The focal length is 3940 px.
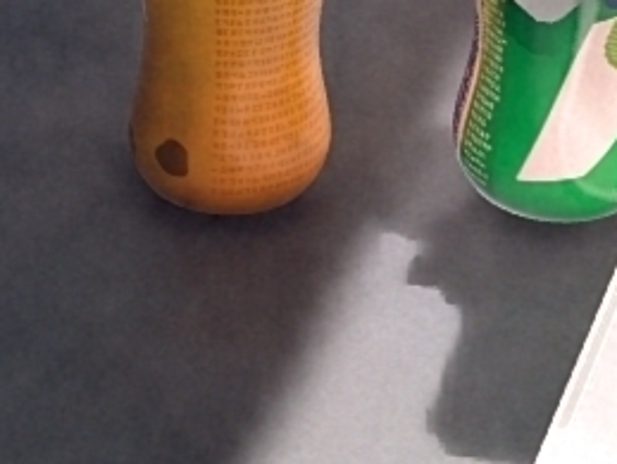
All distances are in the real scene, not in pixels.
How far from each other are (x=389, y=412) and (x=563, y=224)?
0.086 metres

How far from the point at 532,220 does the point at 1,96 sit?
0.133m

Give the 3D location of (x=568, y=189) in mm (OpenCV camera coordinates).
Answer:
(57, -9, 863)

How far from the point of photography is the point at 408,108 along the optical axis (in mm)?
936

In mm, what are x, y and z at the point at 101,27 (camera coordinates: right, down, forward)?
(-51, -50, 964)

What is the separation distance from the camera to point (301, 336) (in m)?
0.853

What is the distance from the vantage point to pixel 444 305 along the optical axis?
86.5cm

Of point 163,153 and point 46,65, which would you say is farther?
point 46,65

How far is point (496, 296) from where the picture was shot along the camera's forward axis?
0.869 m

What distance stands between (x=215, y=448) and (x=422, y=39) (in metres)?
0.180

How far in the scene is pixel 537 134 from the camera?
0.859 metres

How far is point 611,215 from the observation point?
0.898m

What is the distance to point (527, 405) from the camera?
0.834 meters

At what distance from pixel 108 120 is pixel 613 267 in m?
0.129

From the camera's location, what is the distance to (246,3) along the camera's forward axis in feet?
2.818

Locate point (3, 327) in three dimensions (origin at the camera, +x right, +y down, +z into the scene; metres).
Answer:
(-0.066, 0.021, 0.853)

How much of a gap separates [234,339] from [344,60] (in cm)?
12.4

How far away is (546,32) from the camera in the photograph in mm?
844

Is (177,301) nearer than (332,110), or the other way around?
(177,301)

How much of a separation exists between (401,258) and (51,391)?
0.093 metres
